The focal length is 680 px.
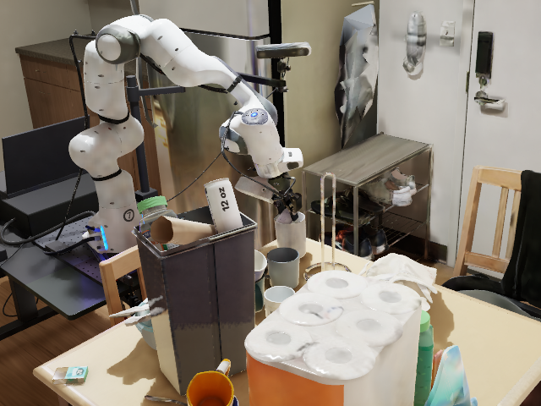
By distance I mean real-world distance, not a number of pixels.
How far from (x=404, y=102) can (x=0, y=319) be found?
2191mm

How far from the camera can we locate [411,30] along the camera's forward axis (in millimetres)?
3115

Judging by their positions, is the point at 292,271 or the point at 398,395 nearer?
the point at 398,395

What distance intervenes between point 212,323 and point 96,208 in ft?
3.72

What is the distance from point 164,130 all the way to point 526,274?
1.83 meters

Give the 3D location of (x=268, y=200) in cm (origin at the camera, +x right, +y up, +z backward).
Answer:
(-0.6, 0.6, -177.1)

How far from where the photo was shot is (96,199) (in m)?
2.41

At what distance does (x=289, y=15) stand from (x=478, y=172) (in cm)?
104.5

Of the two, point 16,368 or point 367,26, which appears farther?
point 367,26

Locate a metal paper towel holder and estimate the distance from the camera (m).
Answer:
(322, 205), 1.791 m

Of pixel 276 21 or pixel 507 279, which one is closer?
pixel 507 279

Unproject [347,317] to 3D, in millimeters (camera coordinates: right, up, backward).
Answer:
(133, -197, -1168)

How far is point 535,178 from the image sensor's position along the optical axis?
2168 millimetres

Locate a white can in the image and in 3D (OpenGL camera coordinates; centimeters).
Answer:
[229, 219], at (-8.4, -3.4, -139.2)

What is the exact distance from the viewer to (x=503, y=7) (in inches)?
111.47

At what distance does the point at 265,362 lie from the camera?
1084 mm

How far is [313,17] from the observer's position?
2925 millimetres

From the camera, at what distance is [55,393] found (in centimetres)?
267.8

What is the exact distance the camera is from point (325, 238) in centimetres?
318.1
